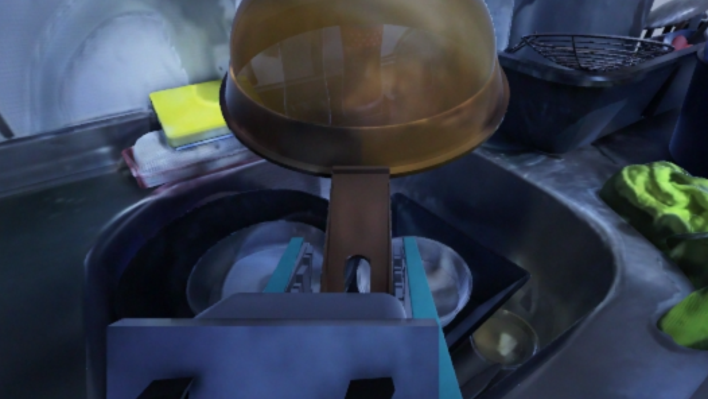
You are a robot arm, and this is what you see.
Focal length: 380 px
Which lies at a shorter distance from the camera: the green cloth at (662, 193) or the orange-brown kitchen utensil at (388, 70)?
That's the orange-brown kitchen utensil.

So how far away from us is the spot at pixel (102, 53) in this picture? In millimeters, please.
That's 401 mm.

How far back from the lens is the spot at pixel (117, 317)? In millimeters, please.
293 mm.

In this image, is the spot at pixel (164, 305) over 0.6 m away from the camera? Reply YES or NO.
NO.

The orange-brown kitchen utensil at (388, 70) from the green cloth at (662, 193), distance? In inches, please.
It's about 11.9 in.

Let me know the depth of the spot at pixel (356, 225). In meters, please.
I'd estimate 0.165 m.

